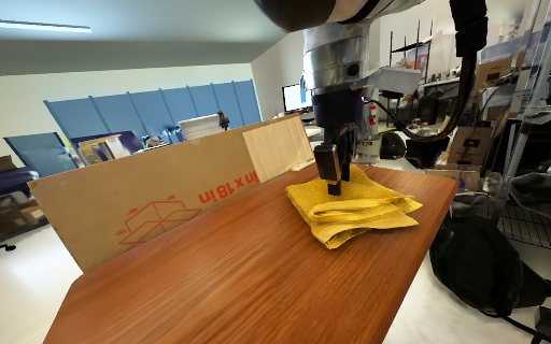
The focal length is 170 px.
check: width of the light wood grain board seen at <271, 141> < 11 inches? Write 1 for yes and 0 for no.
1

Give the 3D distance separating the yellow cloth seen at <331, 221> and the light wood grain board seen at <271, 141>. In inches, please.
roughly 12.3 inches

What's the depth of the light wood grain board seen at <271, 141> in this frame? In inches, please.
roughly 19.5 inches

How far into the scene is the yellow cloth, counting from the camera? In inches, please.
roughly 9.8 inches

